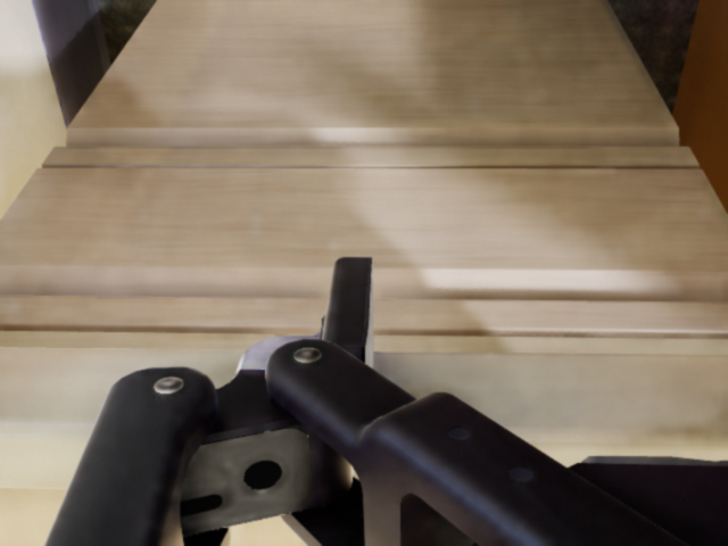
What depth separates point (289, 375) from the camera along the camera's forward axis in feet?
0.351

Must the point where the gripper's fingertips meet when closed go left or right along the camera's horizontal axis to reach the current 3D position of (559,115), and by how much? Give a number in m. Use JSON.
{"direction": "right", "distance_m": 0.078}

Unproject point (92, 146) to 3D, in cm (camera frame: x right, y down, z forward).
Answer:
(-17.2, -8.0, 51.2)

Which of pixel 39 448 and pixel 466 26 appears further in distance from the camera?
pixel 466 26

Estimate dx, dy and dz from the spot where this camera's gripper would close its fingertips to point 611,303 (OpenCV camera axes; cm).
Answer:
(6.7, 1.4, 20.0)

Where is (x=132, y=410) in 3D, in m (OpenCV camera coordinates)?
(-0.029, 0.017, 0.102)

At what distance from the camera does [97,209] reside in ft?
1.435

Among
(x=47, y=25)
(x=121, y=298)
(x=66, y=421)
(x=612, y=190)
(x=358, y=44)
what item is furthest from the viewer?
(x=47, y=25)

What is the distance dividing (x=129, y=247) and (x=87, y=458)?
32.9cm

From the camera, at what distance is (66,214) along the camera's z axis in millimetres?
435

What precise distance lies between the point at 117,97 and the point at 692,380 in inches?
18.82

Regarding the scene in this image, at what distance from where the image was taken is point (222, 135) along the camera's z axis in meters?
0.509

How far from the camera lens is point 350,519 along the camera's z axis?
0.376 feet

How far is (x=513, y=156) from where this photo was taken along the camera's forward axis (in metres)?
0.473

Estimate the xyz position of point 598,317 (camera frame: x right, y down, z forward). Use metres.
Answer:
(0.104, 0.020, 0.359)

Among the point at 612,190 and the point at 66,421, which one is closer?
the point at 66,421

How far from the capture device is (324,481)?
0.375 feet

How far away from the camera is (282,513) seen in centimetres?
11.4

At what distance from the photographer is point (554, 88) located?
54.4cm

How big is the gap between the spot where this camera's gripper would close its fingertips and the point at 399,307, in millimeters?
203

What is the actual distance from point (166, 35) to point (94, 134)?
0.156m

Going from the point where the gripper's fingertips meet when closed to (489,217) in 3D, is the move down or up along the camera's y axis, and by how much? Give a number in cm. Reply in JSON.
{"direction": "up", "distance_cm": 2.9}

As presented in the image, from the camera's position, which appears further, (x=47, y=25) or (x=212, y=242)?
(x=47, y=25)

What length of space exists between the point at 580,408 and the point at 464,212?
0.286 metres

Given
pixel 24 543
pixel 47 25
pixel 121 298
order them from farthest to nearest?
pixel 47 25 → pixel 121 298 → pixel 24 543

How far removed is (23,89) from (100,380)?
60.5 cm

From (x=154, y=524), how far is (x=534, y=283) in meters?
0.320
